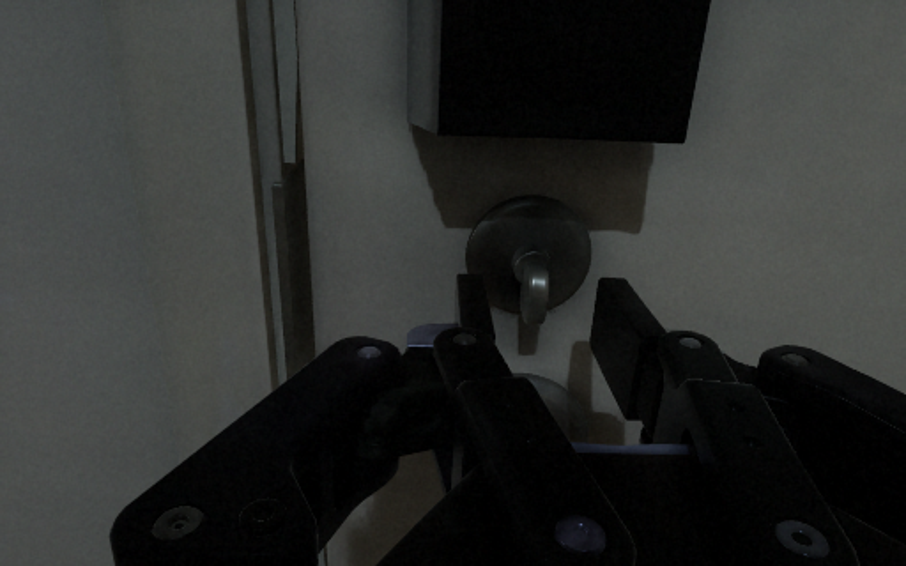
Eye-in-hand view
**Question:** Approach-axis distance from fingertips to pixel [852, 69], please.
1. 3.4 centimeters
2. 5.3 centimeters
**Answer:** 1

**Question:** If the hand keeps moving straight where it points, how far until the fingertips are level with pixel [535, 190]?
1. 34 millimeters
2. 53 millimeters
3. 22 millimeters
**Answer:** 1

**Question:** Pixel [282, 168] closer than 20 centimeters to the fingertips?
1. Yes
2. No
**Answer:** 1

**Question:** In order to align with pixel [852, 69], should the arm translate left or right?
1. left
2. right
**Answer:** 2

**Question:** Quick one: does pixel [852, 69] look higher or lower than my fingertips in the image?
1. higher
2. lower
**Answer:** 1

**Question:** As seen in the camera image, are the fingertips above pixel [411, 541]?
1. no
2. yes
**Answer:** 2

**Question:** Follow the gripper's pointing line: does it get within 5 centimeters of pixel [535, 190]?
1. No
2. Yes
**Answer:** 2

